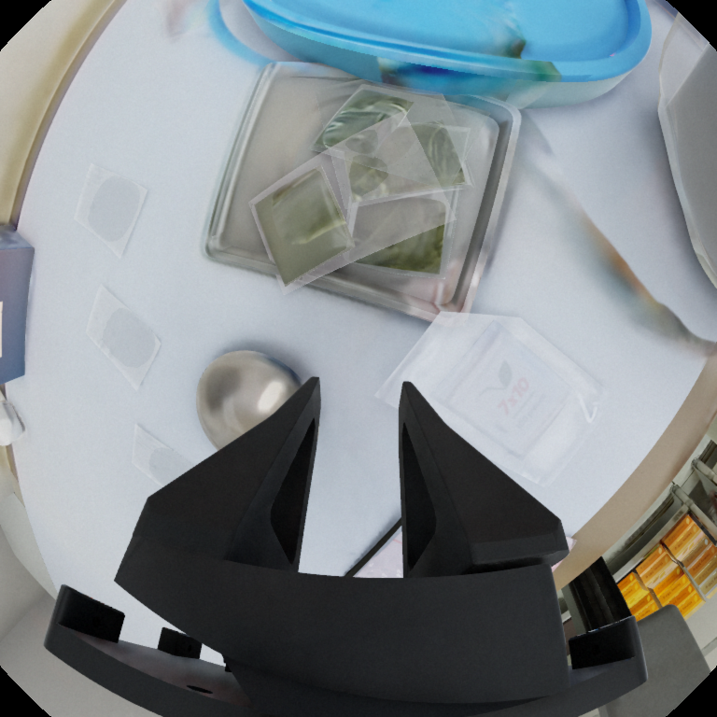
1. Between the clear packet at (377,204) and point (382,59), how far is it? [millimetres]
87
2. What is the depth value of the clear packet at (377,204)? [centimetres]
14.9
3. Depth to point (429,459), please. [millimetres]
69
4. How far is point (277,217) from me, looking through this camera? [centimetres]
16.6
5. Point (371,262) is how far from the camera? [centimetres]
17.7
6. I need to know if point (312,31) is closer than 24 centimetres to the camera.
Yes
